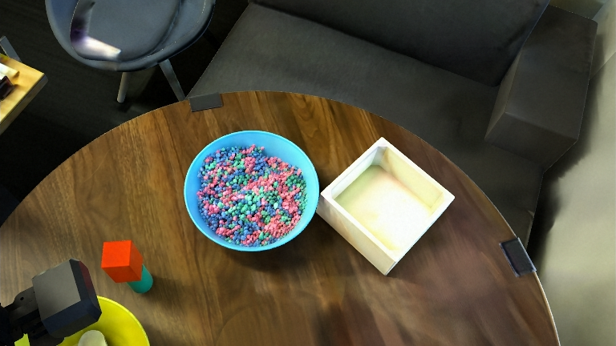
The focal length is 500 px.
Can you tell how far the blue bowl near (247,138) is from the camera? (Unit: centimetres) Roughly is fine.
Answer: The camera is 69 cm from the blue bowl near (247,138).
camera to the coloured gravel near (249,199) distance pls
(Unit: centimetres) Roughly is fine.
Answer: Close to 66 cm.
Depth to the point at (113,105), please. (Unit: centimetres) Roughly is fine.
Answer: It's roughly 200 cm from the lens.
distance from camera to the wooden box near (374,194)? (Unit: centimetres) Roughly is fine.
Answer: I'd say 72 cm.
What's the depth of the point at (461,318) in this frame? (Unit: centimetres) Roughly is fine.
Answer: Estimated at 66 cm.
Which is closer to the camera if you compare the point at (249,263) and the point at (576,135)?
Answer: the point at (249,263)
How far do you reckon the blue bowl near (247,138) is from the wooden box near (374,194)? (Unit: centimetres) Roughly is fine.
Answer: Close to 20 cm.
